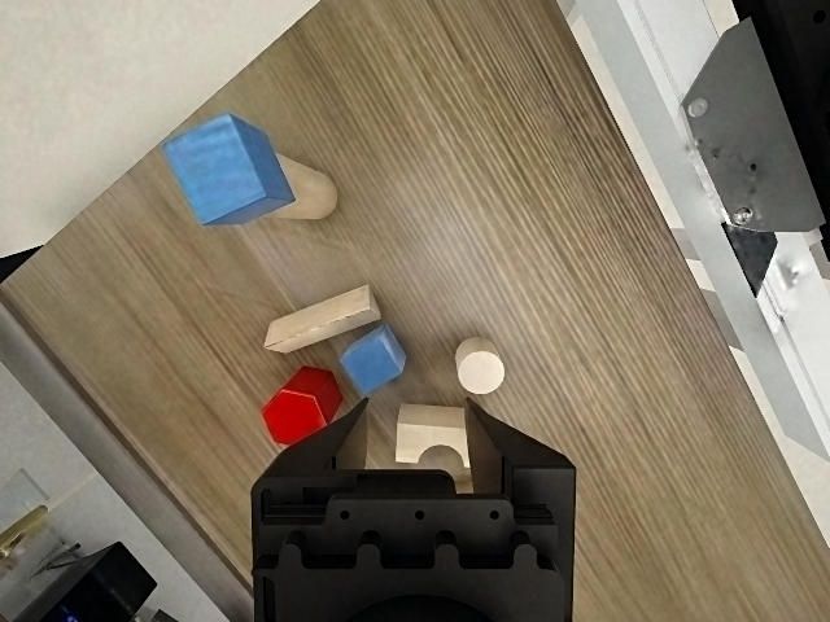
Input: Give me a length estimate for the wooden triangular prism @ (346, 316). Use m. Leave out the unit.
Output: 0.077
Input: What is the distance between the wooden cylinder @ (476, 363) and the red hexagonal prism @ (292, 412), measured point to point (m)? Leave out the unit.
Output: 0.118
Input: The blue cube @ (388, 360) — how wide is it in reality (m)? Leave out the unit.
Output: 0.039
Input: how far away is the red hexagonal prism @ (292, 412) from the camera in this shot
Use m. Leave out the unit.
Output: 0.238
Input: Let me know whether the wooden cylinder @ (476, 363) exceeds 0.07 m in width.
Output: no
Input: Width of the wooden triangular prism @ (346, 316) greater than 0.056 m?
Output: no
